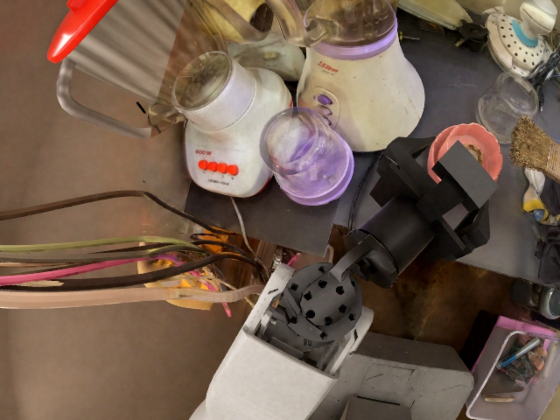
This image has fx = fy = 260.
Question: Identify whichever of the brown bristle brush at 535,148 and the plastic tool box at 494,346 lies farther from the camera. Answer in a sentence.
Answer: The more distant is the plastic tool box.

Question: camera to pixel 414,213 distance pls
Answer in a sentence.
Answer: The camera is 20.2 cm from pixel 414,213.

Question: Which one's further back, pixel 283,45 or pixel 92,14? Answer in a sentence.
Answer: My answer is pixel 283,45.

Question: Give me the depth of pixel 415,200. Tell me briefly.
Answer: Roughly 20.8 cm from the viewpoint.

